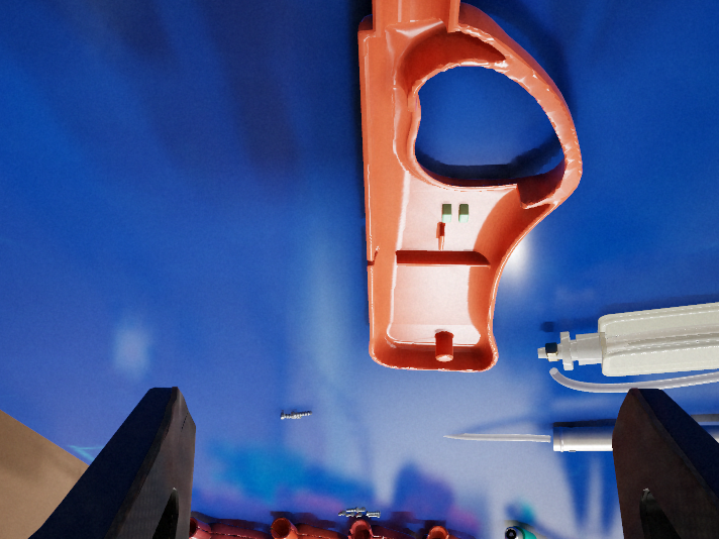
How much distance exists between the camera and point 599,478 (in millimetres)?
371

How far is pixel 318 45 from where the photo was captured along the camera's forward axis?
13.2 cm

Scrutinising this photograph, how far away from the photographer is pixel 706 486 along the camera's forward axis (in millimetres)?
98

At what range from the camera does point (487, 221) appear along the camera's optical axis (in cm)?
17.4

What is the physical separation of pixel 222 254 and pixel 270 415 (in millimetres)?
121

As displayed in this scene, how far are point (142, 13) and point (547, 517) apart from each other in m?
0.39

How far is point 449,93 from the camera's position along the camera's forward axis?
141mm

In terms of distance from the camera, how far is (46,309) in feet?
0.73

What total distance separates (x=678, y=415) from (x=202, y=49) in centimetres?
9.1

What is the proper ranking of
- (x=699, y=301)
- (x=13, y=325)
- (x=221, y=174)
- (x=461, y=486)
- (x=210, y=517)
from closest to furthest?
(x=221, y=174) → (x=699, y=301) → (x=13, y=325) → (x=461, y=486) → (x=210, y=517)

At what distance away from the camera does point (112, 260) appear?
7.78 inches

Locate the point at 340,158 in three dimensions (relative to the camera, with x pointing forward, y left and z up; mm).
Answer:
(159, 4, 21)

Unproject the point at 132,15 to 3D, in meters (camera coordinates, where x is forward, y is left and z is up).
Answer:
(0.127, 0.035, 0.039)

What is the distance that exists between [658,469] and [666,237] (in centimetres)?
8.4

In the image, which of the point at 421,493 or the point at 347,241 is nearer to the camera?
the point at 347,241

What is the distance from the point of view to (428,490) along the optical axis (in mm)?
399

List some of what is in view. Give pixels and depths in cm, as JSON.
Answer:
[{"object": "barrel", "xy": [591, 442], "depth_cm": 29.5}, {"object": "tank", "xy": [632, 352], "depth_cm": 20.9}]
